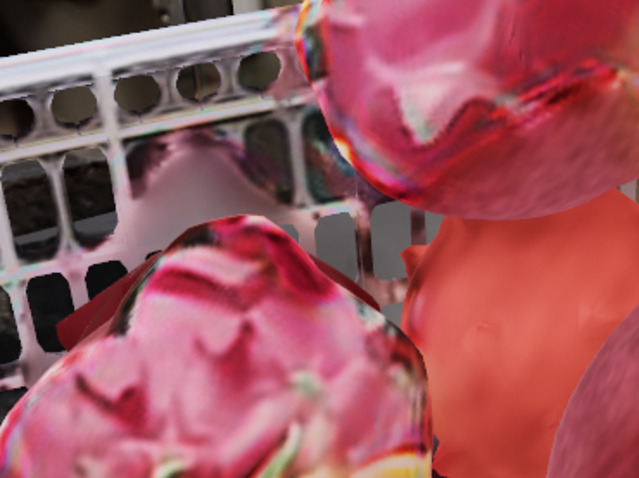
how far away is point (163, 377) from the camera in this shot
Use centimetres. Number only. 37.4
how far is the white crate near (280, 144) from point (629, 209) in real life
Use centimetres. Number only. 9.7
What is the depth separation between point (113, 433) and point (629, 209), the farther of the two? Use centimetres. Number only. 9.6
